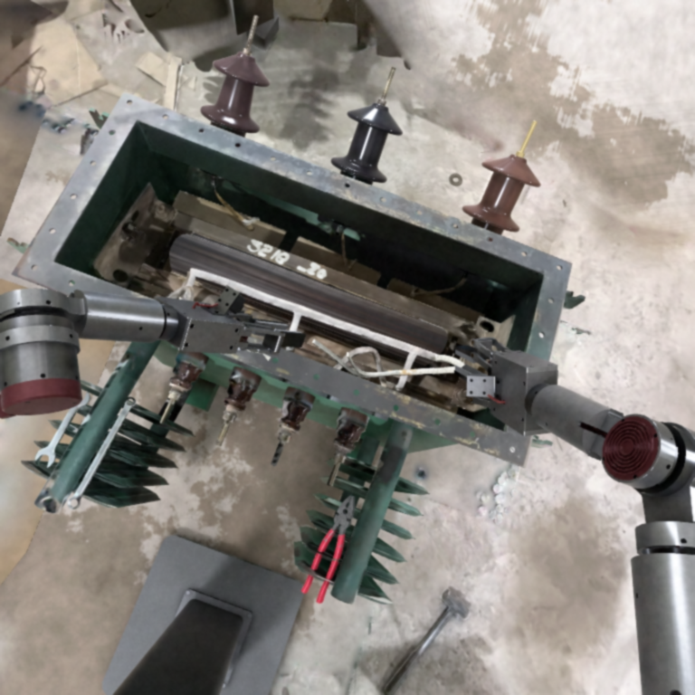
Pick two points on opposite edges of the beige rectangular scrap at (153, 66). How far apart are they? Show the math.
Real span: about 10.6 cm
Edges: (143, 59), (168, 76)
Span in the image = sqrt((168 - 143)^2 + (76 - 59)^2) = 30 px
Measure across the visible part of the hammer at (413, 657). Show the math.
Real span: about 32.0 cm
Edges: (386, 691), (460, 599)
Span in the image = sqrt((460 - 386)^2 + (691 - 599)^2) = 118 px
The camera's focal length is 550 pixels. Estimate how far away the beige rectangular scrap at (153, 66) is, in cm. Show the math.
Distance = focal length * real span / span in the image = 550 * 10.6 / 30 = 194.3 cm
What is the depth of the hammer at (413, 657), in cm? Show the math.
Distance = focal length * real span / span in the image = 550 * 32.0 / 118 = 149.2 cm
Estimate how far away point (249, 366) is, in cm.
94.5
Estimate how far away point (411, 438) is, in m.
1.08
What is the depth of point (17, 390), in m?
0.48
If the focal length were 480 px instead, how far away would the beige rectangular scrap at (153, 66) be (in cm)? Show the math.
Distance = focal length * real span / span in the image = 480 * 10.6 / 30 = 169.6 cm
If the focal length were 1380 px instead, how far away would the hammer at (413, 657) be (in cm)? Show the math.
Distance = focal length * real span / span in the image = 1380 * 32.0 / 118 = 374.2 cm
